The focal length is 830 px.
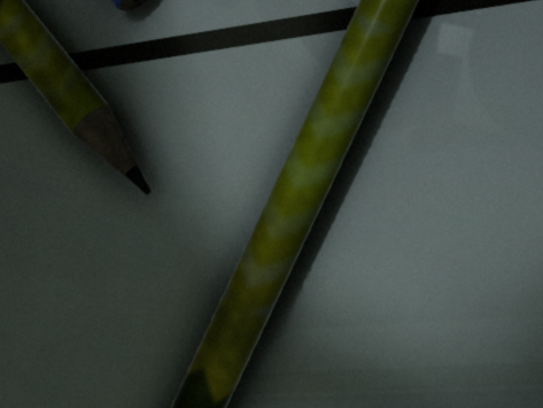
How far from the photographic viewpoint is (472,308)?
12.7cm

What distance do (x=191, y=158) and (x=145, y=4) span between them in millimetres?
28

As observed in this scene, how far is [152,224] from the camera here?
0.139 meters

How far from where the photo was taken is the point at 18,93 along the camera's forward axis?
0.475 feet

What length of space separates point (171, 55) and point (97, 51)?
14 millimetres

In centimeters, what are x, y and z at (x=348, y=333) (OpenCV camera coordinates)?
(1.2, 2.0, 13.1)

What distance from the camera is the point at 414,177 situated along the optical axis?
0.422 ft

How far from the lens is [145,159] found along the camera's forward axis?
0.456 feet

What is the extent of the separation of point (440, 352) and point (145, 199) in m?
0.053

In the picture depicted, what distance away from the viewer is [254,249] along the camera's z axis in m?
0.124

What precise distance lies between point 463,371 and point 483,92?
0.041m

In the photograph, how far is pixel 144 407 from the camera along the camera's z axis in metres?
0.139

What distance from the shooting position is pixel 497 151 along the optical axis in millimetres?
126

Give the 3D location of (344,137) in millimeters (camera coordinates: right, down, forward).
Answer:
(11, -10, 122)

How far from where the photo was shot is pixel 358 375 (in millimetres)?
131

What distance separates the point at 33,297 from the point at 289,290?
4.6cm

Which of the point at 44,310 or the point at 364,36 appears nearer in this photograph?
the point at 364,36

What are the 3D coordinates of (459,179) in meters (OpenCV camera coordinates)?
(0.028, -0.004, 0.127)

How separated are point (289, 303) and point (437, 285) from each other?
2.3 cm
